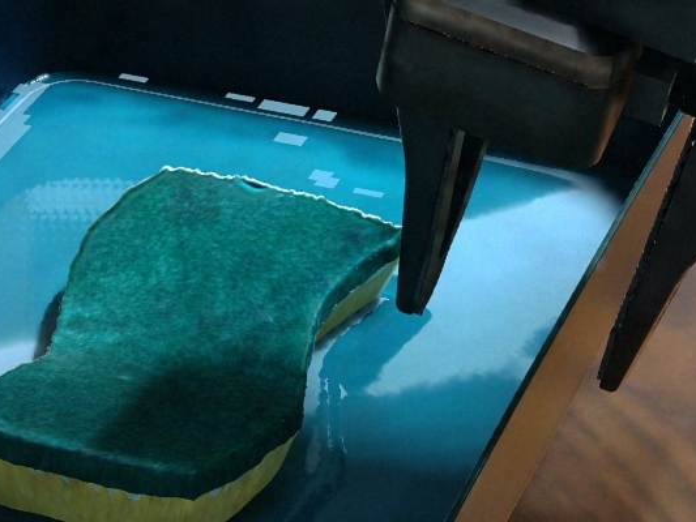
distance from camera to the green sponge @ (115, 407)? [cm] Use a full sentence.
The distance between the lens and the green sponge @ (115, 407) is 62.1 centimetres.
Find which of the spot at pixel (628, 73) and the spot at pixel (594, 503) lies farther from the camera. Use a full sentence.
Between the spot at pixel (628, 73) and the spot at pixel (594, 503), the object deeper in the scene is the spot at pixel (594, 503).
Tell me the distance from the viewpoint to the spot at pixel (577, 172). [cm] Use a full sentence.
The estimated depth of the spot at pixel (577, 172) from the camera is 74.9 centimetres.
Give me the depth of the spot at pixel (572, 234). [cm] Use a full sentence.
From the viewpoint of this photo, the spot at pixel (572, 234) is 72.3 centimetres away.
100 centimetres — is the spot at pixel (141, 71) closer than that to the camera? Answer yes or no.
Yes.
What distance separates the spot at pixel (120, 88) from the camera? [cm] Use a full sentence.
The spot at pixel (120, 88) is at a depth of 78.4 centimetres.
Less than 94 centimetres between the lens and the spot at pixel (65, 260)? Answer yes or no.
Yes.
